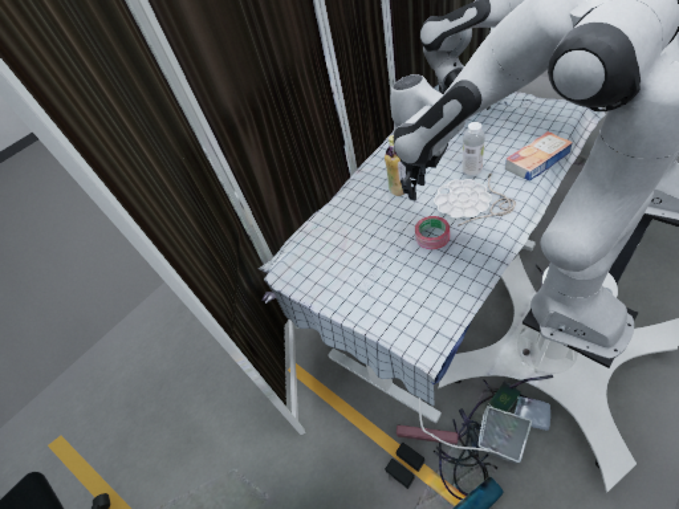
Question: How much farther into the scene does the teal pouch seen at [478, 500] lie than point [210, 80]?
(A) 0.51 meters (B) 0.24 meters
Answer: B

Question: What's the spatial distance between the clear square container seen at [495, 427] and the teal pouch seen at [478, 500]?
(A) 0.25 meters (B) 0.48 meters
Answer: A

Question: Depth-wise, which is further back, the clear square container seen at [495, 427] or the red tape roll seen at [430, 244]?
(A) the red tape roll (B) the clear square container
Answer: B

Question: Is point [621, 226] nearer the camera than the white flower-shaped paint palette seen at [463, 199], or is it the reverse?
(A) point [621, 226] (B) the white flower-shaped paint palette seen at [463, 199]
Answer: A

Question: How far do you reckon the clear plastic bottle seen at [471, 139] is from the white flower-shaped paint palette seen at [463, 199]?
(A) 0.19 meters (B) 1.18 meters (C) 0.35 meters (D) 0.64 meters
Answer: A

Question: Tell me the distance from the viewpoint to point [523, 435].
(A) 1.46 meters (B) 0.37 meters (C) 0.18 meters (D) 0.73 meters
Answer: A

Question: Find the depth of the clear plastic bottle seen at [471, 139].
(A) 2.52 meters (B) 0.67 meters (C) 1.30 meters (D) 0.34 meters
Answer: C

Question: Estimate the camera's range to point [206, 158].
(A) 0.71 meters (B) 1.24 meters
Answer: B

